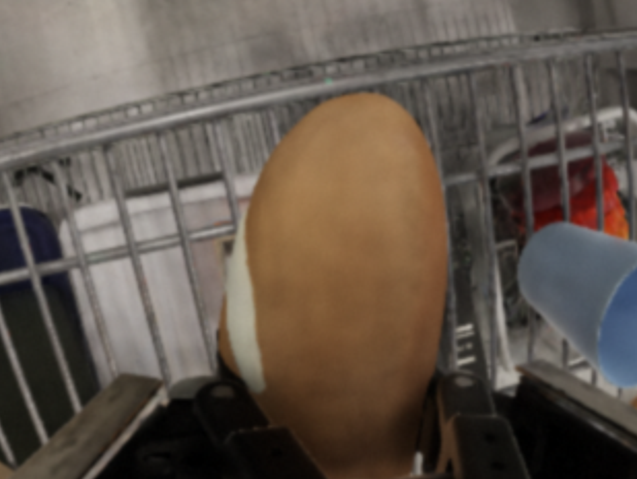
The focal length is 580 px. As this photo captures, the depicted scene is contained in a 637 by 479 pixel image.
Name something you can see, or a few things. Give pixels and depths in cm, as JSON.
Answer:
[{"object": "brown bread loaf", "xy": [324, 310], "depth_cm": 12.0}]

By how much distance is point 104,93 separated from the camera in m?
0.853

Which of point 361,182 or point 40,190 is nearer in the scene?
point 361,182

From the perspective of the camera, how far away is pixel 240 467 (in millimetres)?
91

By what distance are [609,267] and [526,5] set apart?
93.7cm

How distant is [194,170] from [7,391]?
0.466m

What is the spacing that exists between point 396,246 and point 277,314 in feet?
0.095

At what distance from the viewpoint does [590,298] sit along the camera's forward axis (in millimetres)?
183

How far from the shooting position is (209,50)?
872mm

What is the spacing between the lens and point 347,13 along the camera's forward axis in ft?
2.964

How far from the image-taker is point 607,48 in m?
0.221

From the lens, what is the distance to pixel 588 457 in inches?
4.38

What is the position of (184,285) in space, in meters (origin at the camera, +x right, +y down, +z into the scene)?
(-0.150, 0.052, 0.639)

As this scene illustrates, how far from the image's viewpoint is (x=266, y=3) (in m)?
0.872

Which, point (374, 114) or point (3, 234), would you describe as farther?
point (3, 234)

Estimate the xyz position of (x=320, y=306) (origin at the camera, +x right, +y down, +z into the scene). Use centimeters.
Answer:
(0.1, 1.4, 12.0)

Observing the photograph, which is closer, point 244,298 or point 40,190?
point 244,298
